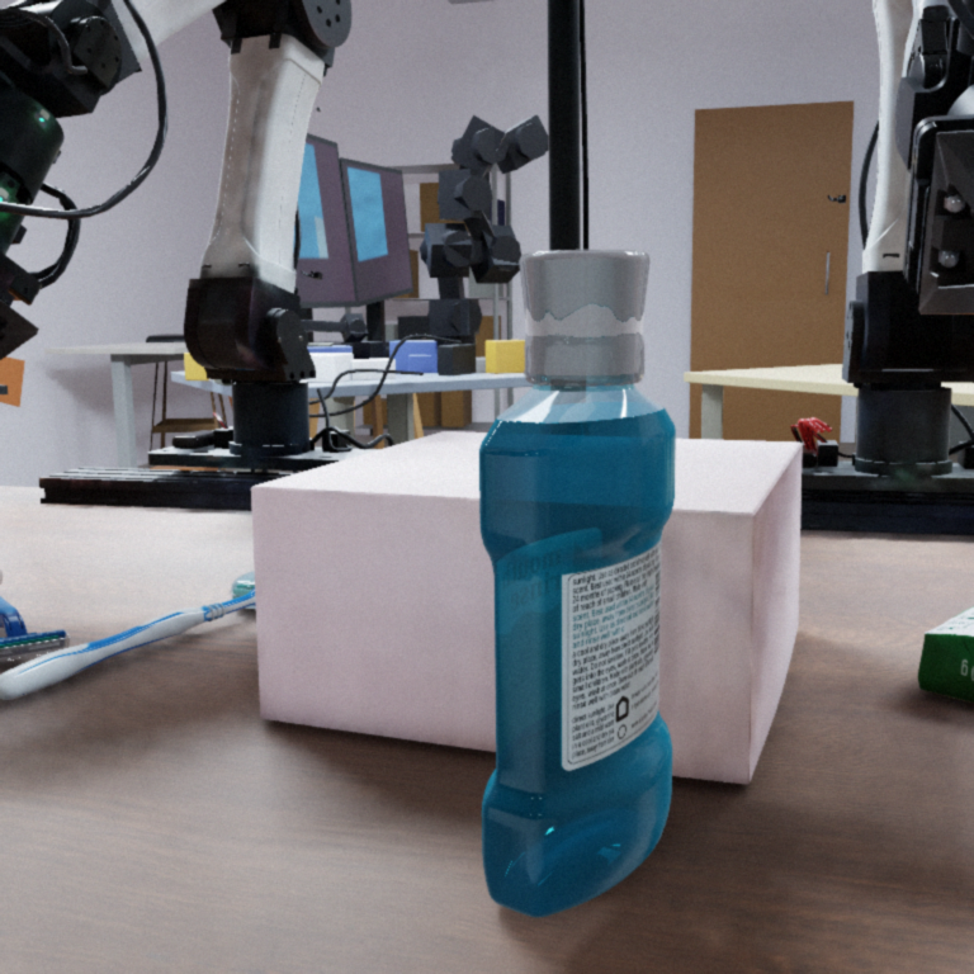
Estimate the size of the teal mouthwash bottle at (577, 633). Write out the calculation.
True size ≈ 13.5 cm
Edges: (577, 387), (577, 905)
Size in the image = 905 - 387 = 518 px
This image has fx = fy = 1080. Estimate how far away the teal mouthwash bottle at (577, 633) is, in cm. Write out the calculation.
Distance from the camera = focal length × true size / size in the image = 1080 × 13.5 / 518 = 28.1 cm
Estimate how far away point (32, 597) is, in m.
0.612
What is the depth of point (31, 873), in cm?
31.2
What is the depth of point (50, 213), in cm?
57.1
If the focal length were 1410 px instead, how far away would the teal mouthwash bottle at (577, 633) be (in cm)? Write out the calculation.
Distance from the camera = focal length × true size / size in the image = 1410 × 13.5 / 518 = 36.7 cm
